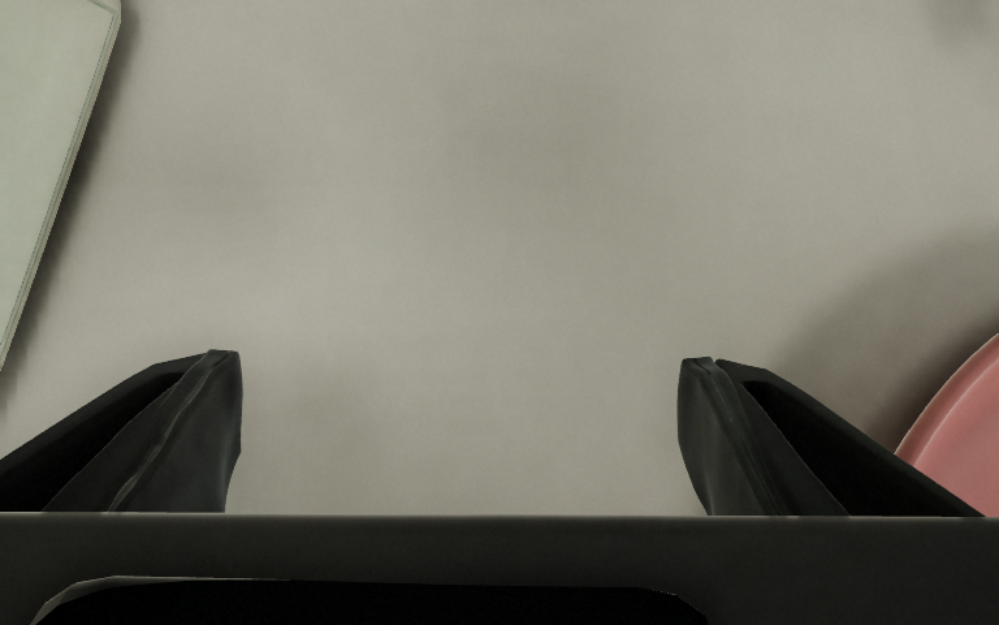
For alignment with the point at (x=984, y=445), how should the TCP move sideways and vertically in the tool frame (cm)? right 8.7 / down 4.1
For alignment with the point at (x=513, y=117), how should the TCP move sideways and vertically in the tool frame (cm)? right 0.6 / up 1.5
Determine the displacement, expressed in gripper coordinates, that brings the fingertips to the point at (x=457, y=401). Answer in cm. left 0.3 / down 2.3 / forward 5.0
